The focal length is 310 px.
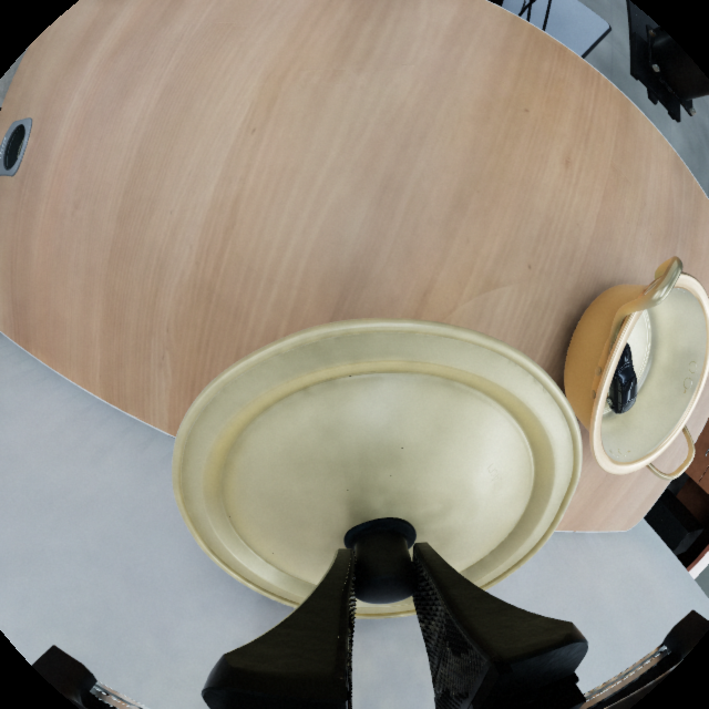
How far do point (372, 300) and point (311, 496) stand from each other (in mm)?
133

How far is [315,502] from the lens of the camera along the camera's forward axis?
0.097m

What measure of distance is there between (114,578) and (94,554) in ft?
0.067

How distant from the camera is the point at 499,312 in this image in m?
0.199

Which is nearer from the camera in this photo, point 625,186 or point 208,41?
point 208,41

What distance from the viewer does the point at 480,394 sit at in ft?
0.308

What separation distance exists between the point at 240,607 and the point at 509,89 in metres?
0.383

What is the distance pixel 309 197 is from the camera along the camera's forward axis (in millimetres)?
176

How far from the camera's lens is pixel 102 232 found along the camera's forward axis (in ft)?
0.575

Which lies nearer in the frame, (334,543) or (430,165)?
(334,543)

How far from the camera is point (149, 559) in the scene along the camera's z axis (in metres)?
0.129

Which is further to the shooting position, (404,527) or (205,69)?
(205,69)

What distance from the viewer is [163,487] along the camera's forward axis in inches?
7.25

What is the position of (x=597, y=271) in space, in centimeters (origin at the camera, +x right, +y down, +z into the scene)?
(19.4, -6.6, 18.7)

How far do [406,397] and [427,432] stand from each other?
0.013 m

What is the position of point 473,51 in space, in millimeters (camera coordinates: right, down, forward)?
(86, -219, 134)

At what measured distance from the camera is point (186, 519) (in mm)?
104
